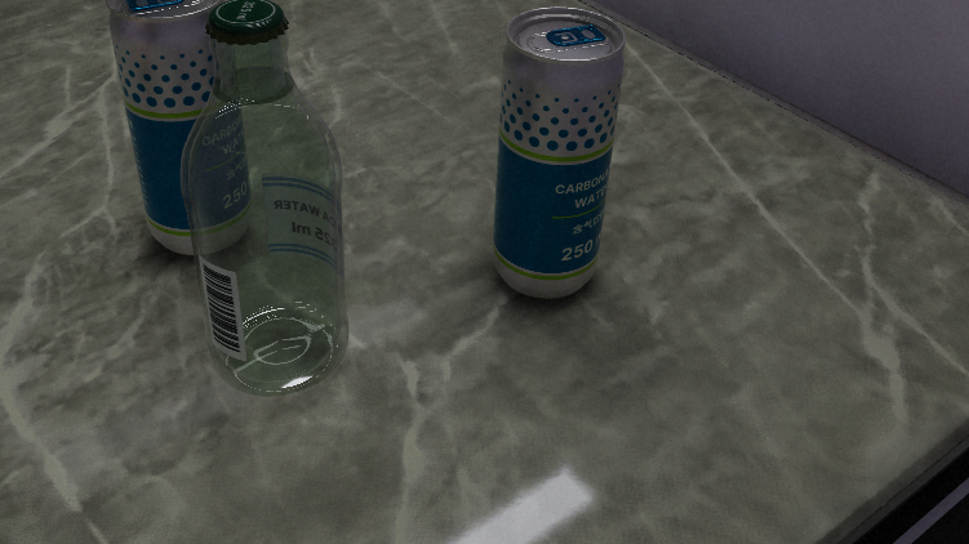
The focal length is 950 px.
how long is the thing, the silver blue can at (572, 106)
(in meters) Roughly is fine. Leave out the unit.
0.14
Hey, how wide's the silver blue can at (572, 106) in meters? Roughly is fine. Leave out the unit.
0.05
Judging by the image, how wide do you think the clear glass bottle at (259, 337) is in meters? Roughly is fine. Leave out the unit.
0.06
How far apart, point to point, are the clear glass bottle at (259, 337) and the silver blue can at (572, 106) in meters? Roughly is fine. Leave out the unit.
0.16
